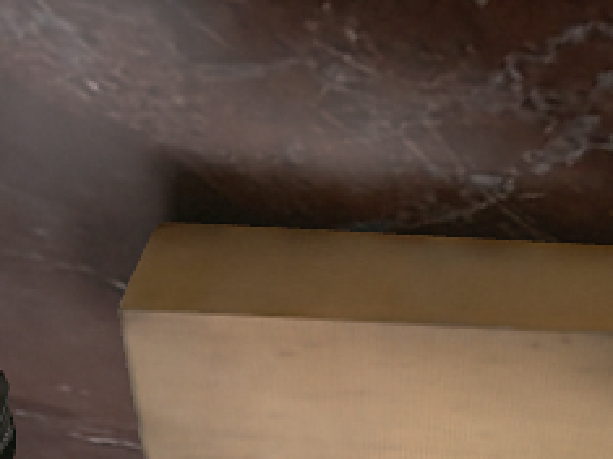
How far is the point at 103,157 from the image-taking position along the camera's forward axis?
10.7cm

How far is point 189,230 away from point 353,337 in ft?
0.077

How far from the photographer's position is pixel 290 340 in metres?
0.100

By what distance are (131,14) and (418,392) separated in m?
0.049

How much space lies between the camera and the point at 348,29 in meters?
0.093

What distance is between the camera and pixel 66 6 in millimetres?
96

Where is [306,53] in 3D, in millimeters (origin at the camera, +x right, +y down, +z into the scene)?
(0, -18, 95)

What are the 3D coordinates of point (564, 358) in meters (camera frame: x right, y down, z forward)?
(0.027, 0.013, 0.096)

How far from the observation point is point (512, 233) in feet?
0.346

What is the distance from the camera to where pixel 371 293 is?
99 millimetres

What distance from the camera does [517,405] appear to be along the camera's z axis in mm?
101

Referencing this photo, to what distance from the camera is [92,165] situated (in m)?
0.108

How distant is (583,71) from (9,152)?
0.062m

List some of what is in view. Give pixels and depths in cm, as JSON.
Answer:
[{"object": "plain wood block", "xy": [277, 301], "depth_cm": 9.9}]

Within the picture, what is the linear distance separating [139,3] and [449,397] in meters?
0.051
